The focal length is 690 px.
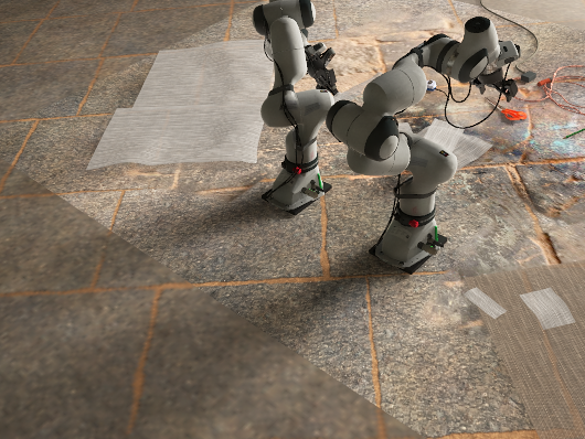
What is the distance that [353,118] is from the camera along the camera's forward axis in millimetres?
1812

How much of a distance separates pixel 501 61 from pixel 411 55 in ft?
0.951

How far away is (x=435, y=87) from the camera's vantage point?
3091 millimetres

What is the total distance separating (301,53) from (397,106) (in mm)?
623

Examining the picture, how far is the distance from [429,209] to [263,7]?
89.9 cm

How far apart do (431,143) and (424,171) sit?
8.6cm

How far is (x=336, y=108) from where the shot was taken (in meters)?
1.854

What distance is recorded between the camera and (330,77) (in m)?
2.822

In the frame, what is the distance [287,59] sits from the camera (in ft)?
7.572

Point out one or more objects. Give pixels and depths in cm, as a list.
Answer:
- light gray mesh sheet (217,64): 343.5 cm
- large brown mesh sheet (549,376): 185.3 cm
- small gray mesh scrap (478,296): 209.8 cm

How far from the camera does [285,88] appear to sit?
231.6 centimetres

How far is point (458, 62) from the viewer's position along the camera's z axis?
195.4 centimetres

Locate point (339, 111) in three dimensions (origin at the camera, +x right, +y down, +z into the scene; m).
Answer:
(0.125, -0.286, 1.845)

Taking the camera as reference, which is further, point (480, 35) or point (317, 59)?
point (317, 59)

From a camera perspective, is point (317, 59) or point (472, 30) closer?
point (472, 30)

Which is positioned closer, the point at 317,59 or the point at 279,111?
the point at 279,111

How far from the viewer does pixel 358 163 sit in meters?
1.893

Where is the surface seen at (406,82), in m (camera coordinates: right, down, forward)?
(0.297, -0.358, 1.812)
